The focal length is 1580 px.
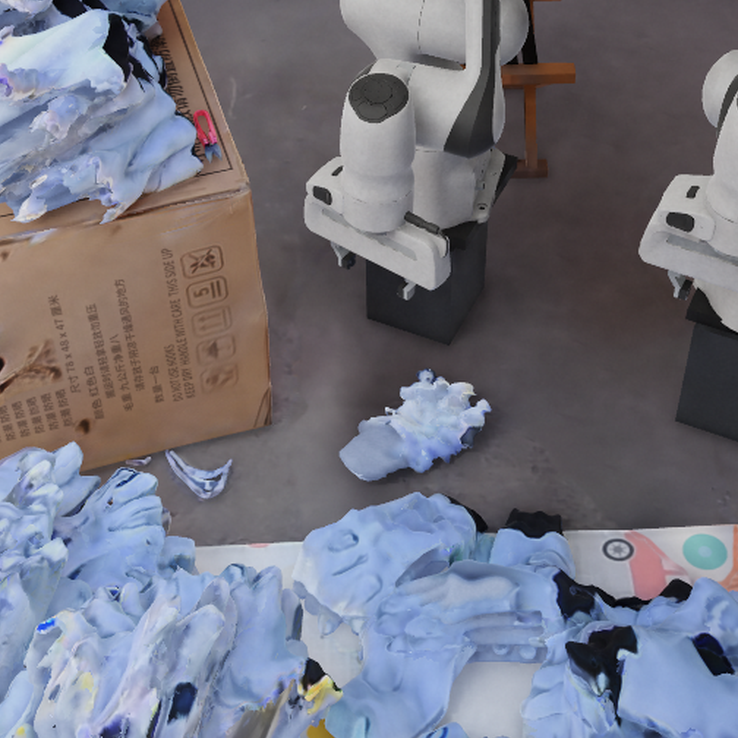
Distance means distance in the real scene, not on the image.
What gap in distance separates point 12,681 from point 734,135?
0.986 meters

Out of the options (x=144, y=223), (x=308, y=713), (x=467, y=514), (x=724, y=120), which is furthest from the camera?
(x=467, y=514)

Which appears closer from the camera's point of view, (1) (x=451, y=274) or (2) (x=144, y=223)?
(2) (x=144, y=223)

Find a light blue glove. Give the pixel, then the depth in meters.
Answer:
[391, 441], 2.236 meters

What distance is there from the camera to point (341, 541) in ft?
6.737

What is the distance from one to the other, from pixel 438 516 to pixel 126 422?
1.515 ft

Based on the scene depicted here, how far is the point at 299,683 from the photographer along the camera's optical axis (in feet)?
5.754

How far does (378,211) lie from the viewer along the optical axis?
6.108 ft

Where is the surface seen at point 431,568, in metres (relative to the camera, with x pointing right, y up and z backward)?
(0.083, -0.266, -2.106)

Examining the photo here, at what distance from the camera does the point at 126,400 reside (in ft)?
7.190

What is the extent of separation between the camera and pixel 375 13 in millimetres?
2060

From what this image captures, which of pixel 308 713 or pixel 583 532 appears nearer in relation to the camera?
pixel 308 713

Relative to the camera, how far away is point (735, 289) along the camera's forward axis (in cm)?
172.3

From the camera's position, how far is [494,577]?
6.602ft

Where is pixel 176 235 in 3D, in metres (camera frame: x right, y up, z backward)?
(-0.244, 0.170, -1.999)

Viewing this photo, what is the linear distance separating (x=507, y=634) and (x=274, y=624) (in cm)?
36.3

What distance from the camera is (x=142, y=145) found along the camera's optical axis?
192.9 centimetres

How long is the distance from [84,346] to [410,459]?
48.9 centimetres
